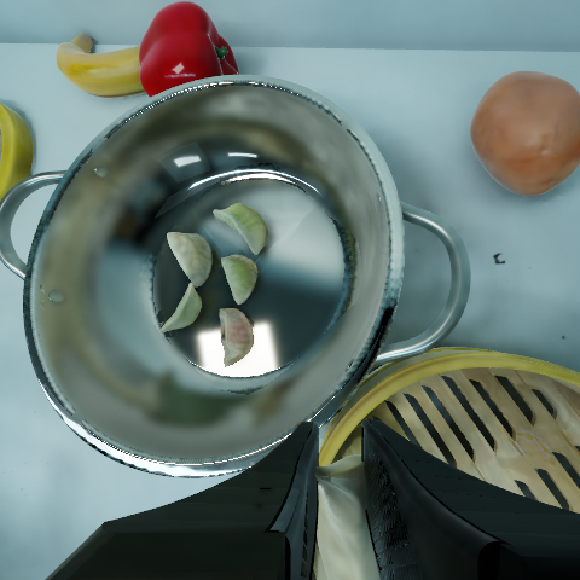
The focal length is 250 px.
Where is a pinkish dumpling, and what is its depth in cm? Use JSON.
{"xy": [232, 326], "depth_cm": 21.5}
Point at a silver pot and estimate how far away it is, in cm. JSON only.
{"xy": [141, 381], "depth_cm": 20.9}
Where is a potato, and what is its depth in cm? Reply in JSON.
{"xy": [509, 123], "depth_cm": 17.2}
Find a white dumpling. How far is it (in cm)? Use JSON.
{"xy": [193, 253], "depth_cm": 22.8}
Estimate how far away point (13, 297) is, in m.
0.279
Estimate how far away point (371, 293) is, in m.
0.185
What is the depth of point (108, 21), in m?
0.301
